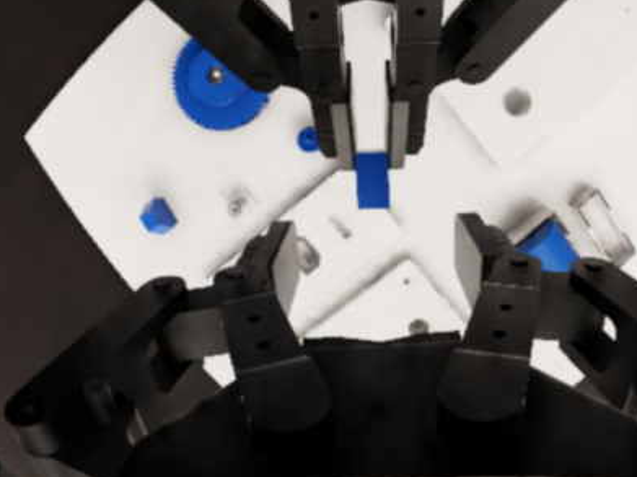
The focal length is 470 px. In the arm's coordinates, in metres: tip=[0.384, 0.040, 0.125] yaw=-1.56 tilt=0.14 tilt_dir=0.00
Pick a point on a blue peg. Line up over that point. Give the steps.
Blue peg: at (369, 165)
Where the gripper would land: (373, 193)
Gap right in the picture ≈ -0.002 m
Gap up in the picture ≈ 0.025 m
Picture right, in the arm's axes = (cos(yaw), sin(yaw)) = (cos(-1.56), sin(-1.56)) = (0.011, -1.000)
Picture up, in the arm's axes = (-sin(yaw), cos(yaw)) = (1.000, 0.011)
Move = gap right × picture right + gap up × picture up = -0.002 × (0.011, -1.000) + 0.025 × (1.000, 0.011) = (0.025, 0.002) m
New position = tip + move = (0.384, 0.040) + (0.025, 0.002) = (0.409, 0.042) m
Length of the move = √(0.025² + 0.002²) = 0.025 m
Lined up already (within 0.02 m)? 0.025 ≥ 0.02, so no
